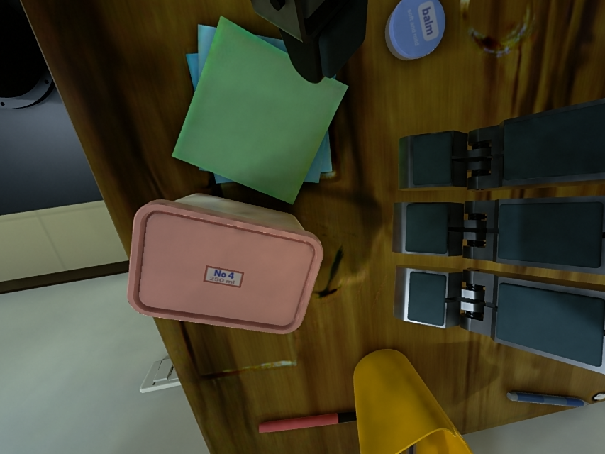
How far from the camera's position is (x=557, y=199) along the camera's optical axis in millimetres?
99

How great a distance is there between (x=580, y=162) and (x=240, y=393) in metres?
0.337

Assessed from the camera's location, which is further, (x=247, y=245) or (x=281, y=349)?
(x=281, y=349)

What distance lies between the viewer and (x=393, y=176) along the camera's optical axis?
24.4 cm

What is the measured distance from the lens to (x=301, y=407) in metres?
0.328

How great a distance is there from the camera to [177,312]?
0.620 ft

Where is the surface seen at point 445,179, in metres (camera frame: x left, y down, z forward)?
(-0.062, -0.020, 0.122)

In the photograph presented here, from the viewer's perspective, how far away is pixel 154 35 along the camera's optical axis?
19.8 centimetres

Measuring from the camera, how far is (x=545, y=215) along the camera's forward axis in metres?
0.100

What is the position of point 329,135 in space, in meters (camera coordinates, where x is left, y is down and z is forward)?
(-0.022, -0.073, 0.229)

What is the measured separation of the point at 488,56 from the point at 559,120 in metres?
0.166

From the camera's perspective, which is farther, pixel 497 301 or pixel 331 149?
pixel 331 149

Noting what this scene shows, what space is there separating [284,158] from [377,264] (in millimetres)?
135

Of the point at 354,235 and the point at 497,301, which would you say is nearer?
the point at 497,301

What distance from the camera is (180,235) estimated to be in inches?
6.72

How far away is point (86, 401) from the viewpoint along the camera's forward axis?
0.540m

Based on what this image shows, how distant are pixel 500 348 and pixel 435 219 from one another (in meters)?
0.304
